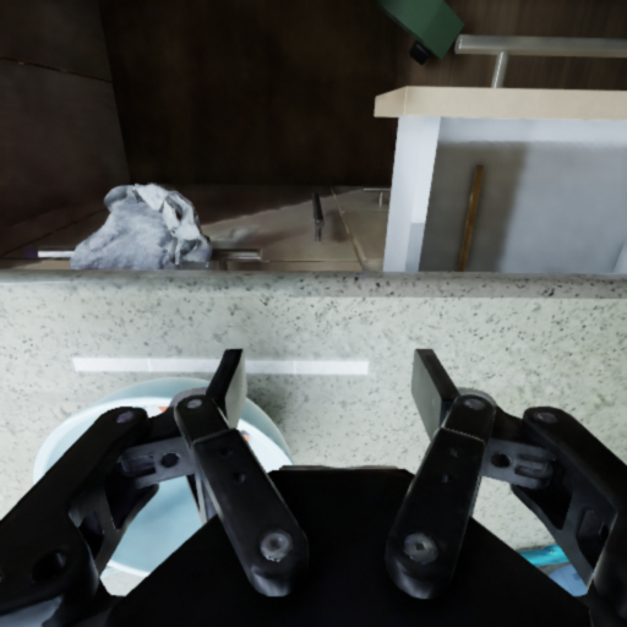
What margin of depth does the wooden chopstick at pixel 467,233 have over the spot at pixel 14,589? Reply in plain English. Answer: 33 cm farther.
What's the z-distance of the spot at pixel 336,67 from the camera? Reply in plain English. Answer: It's about 96 cm away.
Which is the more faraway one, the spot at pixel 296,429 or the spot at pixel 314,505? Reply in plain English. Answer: The spot at pixel 296,429 is deeper.
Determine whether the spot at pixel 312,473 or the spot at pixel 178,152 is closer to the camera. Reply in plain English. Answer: The spot at pixel 312,473 sits closer.
